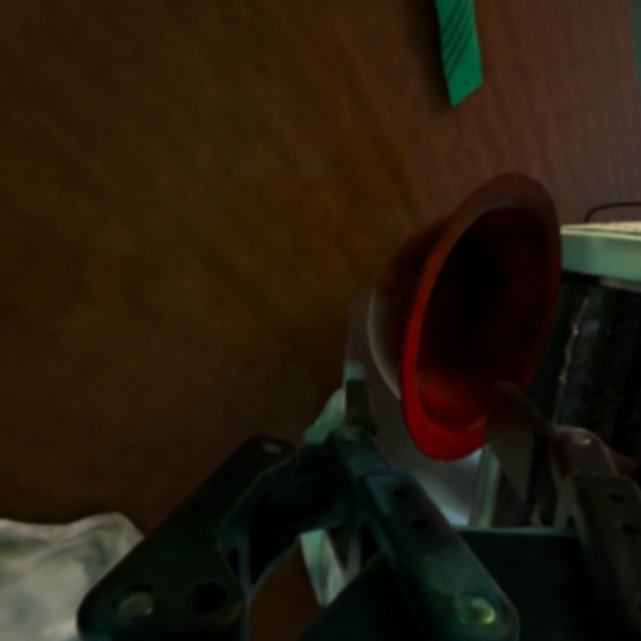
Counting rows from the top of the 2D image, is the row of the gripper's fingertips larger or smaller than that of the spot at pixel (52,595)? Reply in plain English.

The row number is smaller for the gripper's fingertips.

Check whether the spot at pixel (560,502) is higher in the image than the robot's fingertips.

No.

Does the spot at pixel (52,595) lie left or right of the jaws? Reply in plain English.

The side of the gripper that the spot at pixel (52,595) is on is the left.

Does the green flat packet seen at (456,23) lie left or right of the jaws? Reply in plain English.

The side of the gripper that the green flat packet seen at (456,23) is on is the right.

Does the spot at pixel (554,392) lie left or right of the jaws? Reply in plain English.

The side of the gripper that the spot at pixel (554,392) is on is the right.

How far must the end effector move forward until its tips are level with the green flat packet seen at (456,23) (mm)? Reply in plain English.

Only counting the approach direction, the green flat packet seen at (456,23) is forward of the fingertip plane by 169 mm.

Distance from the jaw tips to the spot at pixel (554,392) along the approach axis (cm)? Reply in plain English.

The approach-axis offset between the TCP and the spot at pixel (554,392) is 28 cm.

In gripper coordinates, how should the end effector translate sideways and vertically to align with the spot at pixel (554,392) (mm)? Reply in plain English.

To center the spot at pixel (554,392) on the tool axis, the gripper moves 176 mm to the right and 119 mm down.

